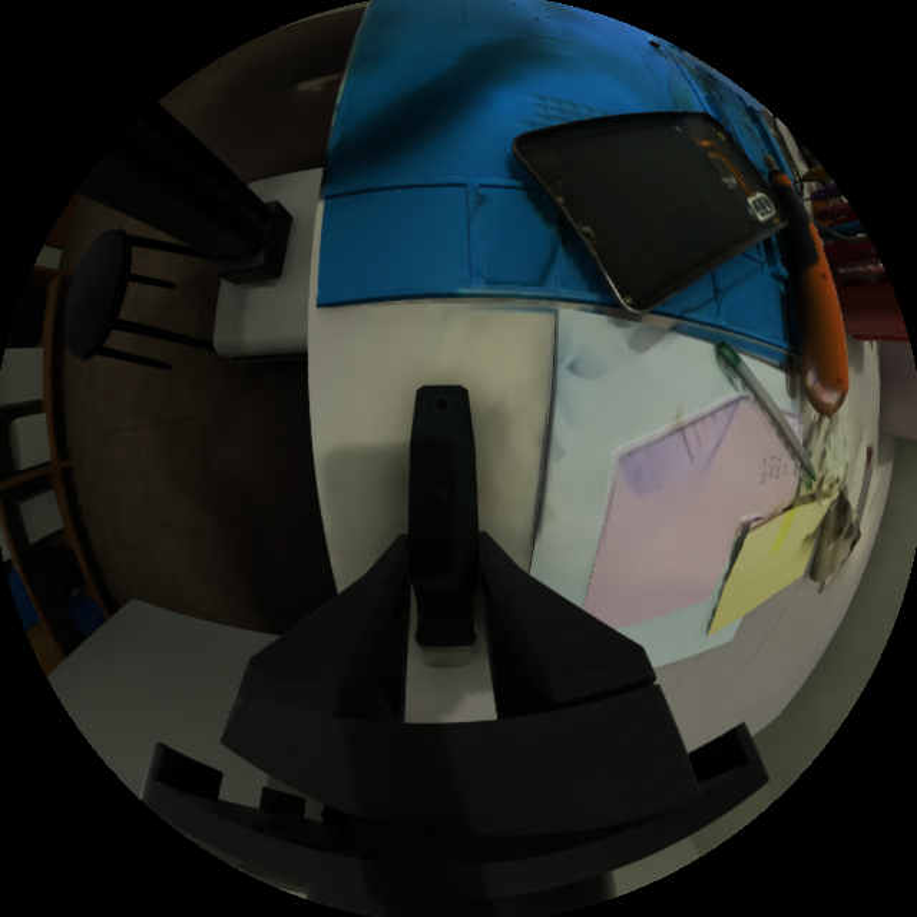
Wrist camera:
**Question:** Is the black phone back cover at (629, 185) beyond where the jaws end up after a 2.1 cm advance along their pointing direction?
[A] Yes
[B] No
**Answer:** A

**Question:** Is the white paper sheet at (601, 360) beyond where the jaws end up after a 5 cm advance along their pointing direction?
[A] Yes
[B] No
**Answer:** B

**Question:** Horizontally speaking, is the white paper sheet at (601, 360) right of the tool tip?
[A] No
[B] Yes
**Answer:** B

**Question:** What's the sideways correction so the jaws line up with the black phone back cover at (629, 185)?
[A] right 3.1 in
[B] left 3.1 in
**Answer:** A

